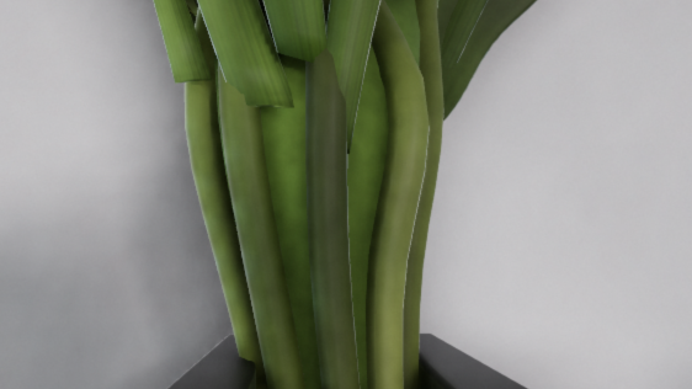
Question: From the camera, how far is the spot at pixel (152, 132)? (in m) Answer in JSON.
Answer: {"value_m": 0.135}

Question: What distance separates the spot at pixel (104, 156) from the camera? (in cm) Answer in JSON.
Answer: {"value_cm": 13.2}

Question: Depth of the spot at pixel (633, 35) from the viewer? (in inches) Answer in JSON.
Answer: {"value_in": 6.0}

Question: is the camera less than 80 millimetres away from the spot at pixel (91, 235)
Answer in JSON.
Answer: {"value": false}

